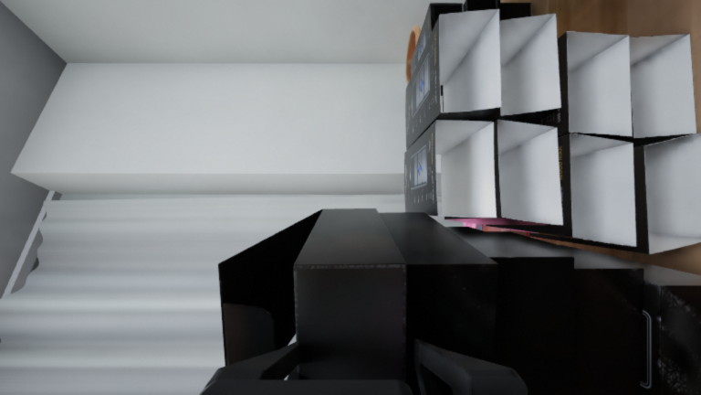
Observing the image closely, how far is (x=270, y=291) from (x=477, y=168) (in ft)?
0.868

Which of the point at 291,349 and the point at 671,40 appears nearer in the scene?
the point at 291,349

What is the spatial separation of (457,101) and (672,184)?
243mm

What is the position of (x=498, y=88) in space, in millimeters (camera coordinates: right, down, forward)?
(149, -110, 297)

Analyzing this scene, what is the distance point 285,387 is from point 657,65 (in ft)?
1.533

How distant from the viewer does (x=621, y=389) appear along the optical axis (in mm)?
216

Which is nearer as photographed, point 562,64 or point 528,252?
point 528,252

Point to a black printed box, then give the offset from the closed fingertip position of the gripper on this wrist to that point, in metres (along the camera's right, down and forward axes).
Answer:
(463,173), offset (0.143, -0.123, 0.213)

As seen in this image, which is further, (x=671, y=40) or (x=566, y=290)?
(x=671, y=40)

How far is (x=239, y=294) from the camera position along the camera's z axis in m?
0.175

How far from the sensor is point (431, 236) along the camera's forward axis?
0.794ft

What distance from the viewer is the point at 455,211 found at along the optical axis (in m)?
0.424

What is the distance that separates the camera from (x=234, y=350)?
6.41 inches

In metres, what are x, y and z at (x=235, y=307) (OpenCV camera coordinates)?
(-0.062, 0.059, 0.159)

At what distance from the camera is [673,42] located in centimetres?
30.6

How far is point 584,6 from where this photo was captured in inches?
16.66

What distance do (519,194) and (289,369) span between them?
0.342 m

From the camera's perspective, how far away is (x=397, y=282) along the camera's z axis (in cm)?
15.4
